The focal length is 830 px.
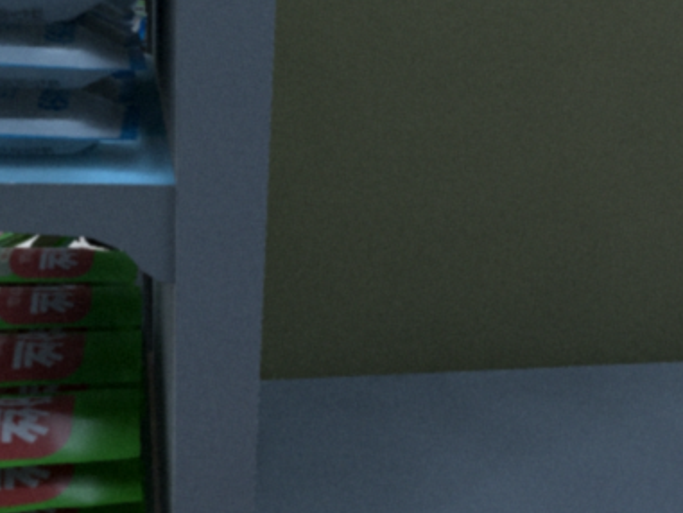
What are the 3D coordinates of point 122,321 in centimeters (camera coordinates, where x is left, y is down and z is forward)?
(26.9, 8.0, 101.9)

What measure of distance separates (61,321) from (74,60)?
0.49m

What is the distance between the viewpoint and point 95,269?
1161 mm

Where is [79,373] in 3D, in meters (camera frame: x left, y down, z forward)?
(0.277, 0.124, 0.879)

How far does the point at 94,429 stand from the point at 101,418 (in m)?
0.02

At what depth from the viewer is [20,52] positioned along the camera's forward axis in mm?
584

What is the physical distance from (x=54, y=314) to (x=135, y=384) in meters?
0.14

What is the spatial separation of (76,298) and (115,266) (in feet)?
0.52

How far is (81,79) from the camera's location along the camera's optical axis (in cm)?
60.9

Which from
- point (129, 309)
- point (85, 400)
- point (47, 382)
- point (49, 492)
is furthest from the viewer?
point (129, 309)

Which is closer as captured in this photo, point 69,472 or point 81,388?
point 69,472

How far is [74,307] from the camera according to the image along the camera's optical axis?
1.02m

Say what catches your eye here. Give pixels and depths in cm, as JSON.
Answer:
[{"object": "bags", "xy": [47, 43], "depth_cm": 59.6}]

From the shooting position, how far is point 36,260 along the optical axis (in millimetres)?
1152

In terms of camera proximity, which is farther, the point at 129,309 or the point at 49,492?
the point at 129,309

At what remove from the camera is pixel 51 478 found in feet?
2.49

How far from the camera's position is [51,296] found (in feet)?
3.36

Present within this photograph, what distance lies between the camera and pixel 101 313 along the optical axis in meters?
1.02
